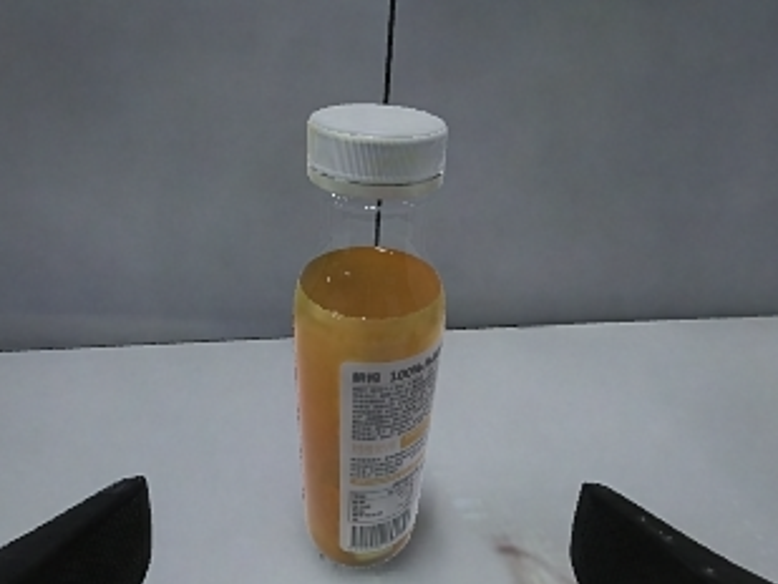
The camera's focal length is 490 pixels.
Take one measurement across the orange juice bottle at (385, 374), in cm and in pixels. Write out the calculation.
Real span ≈ 4.9 cm
Endpoints: (294, 369), (437, 377)
Span in pixels = √((437 − 294)² + (377 − 369)²) = 143 px
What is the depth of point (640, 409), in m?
0.319
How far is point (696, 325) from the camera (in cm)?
40.5
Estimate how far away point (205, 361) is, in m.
0.333
